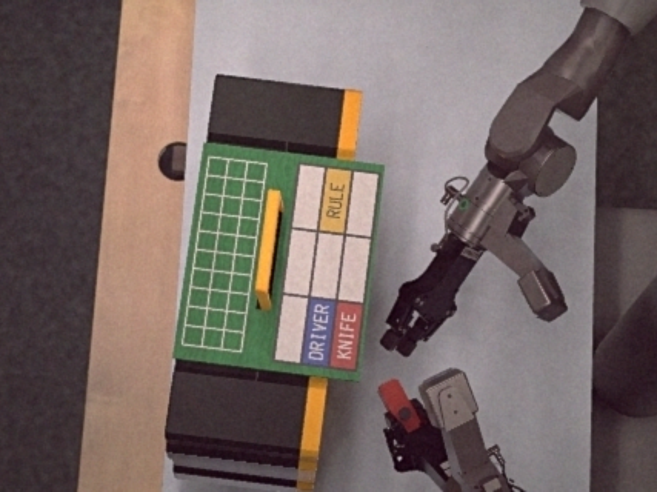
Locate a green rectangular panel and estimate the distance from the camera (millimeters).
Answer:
(319,242), 1959 millimeters

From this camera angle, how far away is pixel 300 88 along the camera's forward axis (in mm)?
2007

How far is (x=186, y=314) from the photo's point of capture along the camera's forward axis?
1.935 meters

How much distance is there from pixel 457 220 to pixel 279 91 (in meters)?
0.257

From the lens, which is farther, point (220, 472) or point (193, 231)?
point (220, 472)

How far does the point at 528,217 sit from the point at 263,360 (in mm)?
358

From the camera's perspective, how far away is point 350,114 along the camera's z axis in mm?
2000

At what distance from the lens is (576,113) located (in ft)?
6.834

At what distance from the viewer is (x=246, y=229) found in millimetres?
1960

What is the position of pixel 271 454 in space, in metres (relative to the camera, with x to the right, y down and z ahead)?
(-0.058, 0.211, 1.933)

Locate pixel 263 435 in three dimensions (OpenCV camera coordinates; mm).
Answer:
(-65, 190, 1913)

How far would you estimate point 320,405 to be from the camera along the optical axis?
6.304 feet

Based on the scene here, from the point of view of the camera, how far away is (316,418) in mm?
1918

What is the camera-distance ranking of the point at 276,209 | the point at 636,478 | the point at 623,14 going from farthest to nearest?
the point at 636,478 → the point at 623,14 → the point at 276,209

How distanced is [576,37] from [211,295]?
50.3cm

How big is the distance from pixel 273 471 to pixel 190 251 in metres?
0.249

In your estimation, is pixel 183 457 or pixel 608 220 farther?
pixel 608 220

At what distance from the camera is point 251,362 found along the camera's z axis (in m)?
1.925
